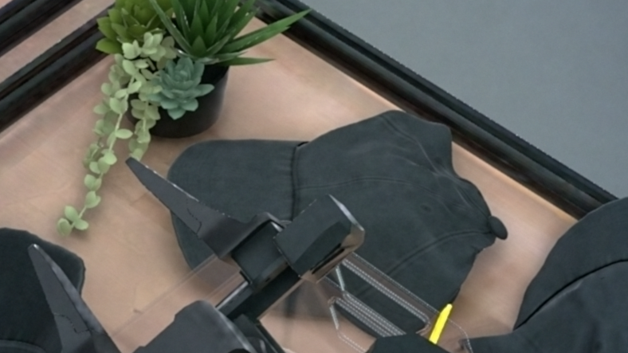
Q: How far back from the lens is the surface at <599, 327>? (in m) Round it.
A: 1.5 m
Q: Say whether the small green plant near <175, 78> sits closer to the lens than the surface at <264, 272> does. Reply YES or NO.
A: NO
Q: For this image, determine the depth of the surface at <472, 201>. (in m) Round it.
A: 1.6 m
